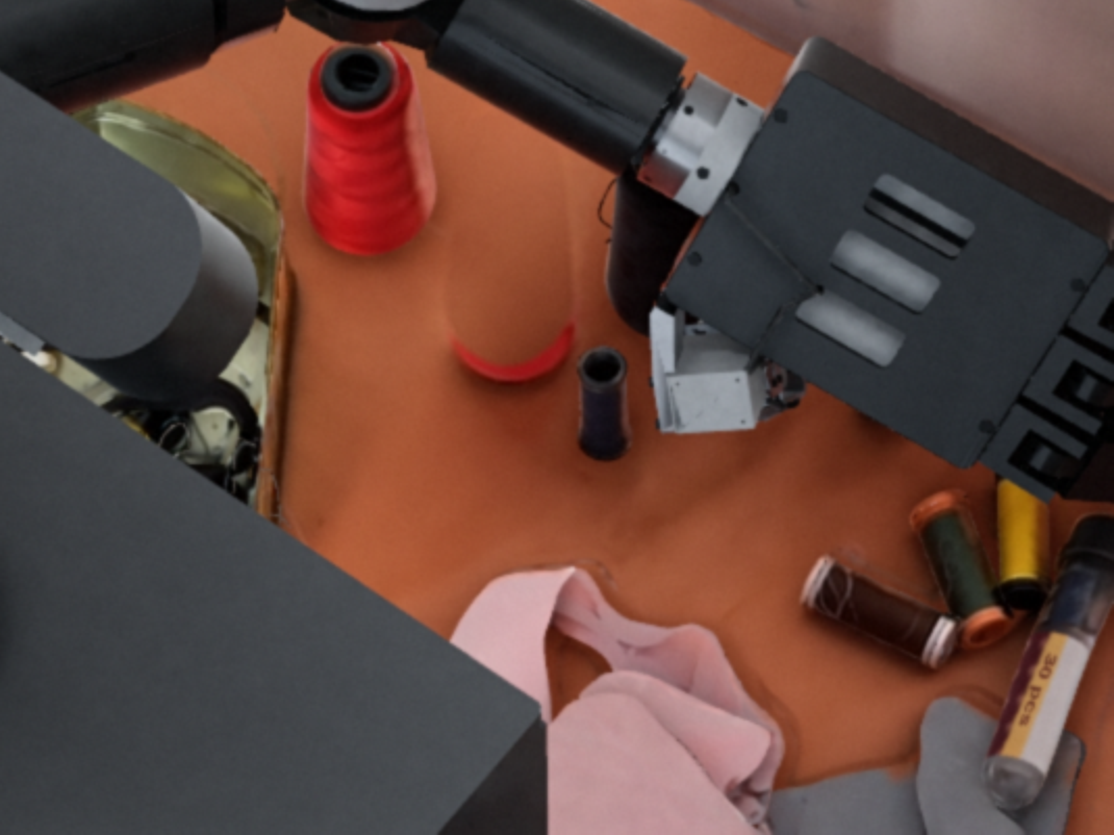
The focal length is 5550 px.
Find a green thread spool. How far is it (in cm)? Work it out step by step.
Location: (948, 538)
Endpoints: (933, 493), (991, 643)
Size in pixels = sqrt((991 - 933)^2 + (643 - 493)^2) = 161 px
Actual size: about 6.3 cm
Depth = focal length * actual size / size in pixels = 5550 * 6.3 / 161 = 217.2 cm
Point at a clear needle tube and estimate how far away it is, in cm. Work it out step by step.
Location: (1060, 663)
Endpoints: (1016, 670), (1076, 693)
Size in pixels = sqrt((1076 - 1016)^2 + (693 - 670)^2) = 64 px
Actual size: about 2.4 cm
Depth = focal length * actual size / size in pixels = 5550 * 2.4 / 64 = 208.1 cm
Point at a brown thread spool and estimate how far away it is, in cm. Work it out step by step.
Location: (915, 623)
Endpoints: (808, 577), (953, 646)
Size in pixels = sqrt((953 - 808)^2 + (646 - 577)^2) = 161 px
Actual size: about 6.1 cm
Depth = focal length * actual size / size in pixels = 5550 * 6.1 / 161 = 210.3 cm
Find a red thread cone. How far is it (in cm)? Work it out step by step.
Location: (346, 121)
Endpoints: (304, 148), (428, 148)
Size in pixels = 428 - 304 = 124 px
Actual size: about 5.0 cm
Depth = focal length * actual size / size in pixels = 5550 * 5.0 / 124 = 223.8 cm
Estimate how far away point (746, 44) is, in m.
2.302
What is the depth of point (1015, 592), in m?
2.142
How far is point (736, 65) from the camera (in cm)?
229.6
